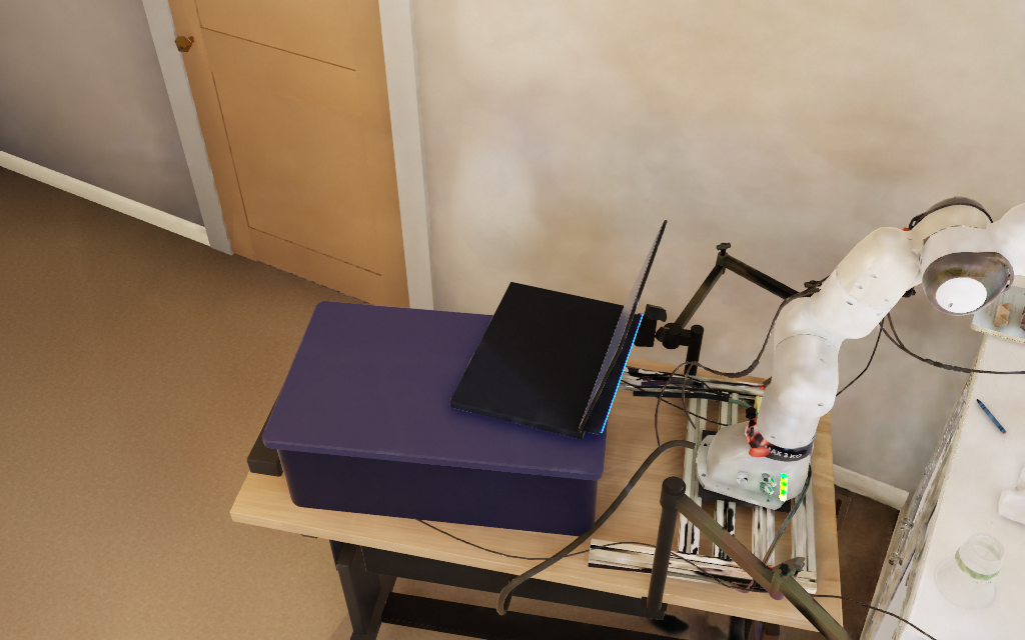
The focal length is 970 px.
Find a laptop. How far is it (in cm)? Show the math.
Location: (537, 363)
Edge pixels: (504, 295), (634, 340)
Size in the image = √((634 − 504)² + (340 − 295)²) = 138 px
True size ≈ 29.7 cm
Distance from the camera = focal length × true size ÷ size in the image = 970 × 29.7 ÷ 138 = 208.8 cm
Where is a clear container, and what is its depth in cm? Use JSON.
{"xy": [961, 582], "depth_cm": 152.4}
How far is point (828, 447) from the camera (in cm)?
206.4
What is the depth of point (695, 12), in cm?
230.5
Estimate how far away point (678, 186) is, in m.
2.638
